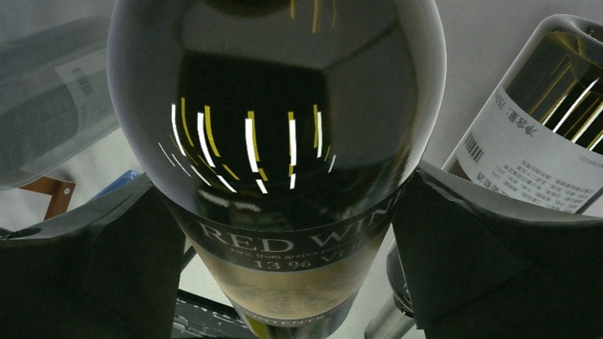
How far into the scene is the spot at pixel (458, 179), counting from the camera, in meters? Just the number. 0.107
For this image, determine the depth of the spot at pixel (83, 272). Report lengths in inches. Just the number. 2.9
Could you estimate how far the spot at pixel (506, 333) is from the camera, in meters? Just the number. 0.078
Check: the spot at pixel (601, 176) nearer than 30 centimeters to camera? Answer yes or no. Yes.
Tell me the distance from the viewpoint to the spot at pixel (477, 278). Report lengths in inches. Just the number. 3.3
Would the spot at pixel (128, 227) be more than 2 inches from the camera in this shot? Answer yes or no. Yes.
